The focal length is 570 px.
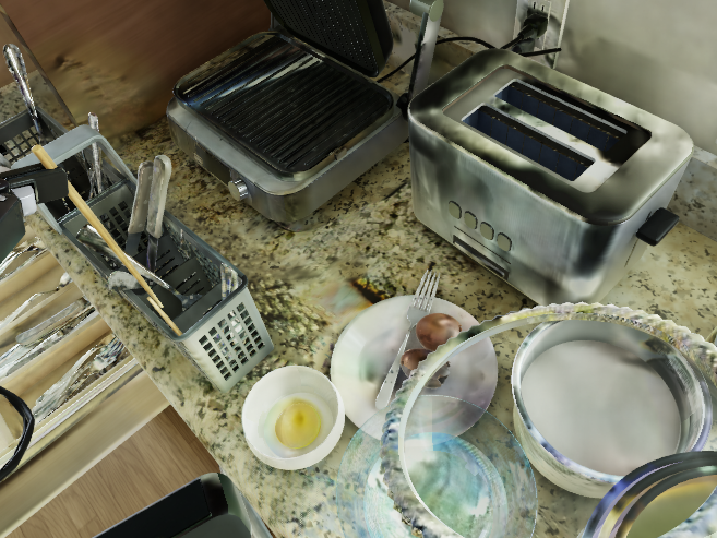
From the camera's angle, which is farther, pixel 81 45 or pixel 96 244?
pixel 81 45

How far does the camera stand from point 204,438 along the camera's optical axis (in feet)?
2.108

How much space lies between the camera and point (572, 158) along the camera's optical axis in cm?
58.6

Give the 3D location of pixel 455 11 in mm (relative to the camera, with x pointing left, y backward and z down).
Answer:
(-144, -844, -382)

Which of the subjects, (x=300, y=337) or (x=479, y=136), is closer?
(x=479, y=136)

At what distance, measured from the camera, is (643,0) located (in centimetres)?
62.4

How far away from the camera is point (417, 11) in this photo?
2.445ft

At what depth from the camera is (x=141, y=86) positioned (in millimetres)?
936

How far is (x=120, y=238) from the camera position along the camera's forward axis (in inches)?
32.12

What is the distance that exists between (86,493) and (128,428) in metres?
0.896

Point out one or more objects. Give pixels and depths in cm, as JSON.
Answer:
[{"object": "electric grill", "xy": [228, 114], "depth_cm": 84.2}, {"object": "brown wooden chopstick", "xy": [76, 196], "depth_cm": 42.4}, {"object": "small white bowl", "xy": [274, 430], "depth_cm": 62.3}, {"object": "fork", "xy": [389, 381], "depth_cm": 63.8}, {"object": "knife", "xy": [155, 224], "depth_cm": 65.1}, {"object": "silver toaster", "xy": [580, 183], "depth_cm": 55.3}]

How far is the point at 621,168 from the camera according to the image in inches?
21.70

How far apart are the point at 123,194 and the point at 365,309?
1.085 ft

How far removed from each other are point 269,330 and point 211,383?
3.73 inches

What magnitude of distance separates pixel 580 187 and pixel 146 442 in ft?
4.801

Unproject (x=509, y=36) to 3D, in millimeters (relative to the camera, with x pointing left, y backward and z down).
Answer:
(-211, -796, -326)

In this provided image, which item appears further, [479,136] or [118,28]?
[118,28]

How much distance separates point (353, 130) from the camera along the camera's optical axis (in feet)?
2.582
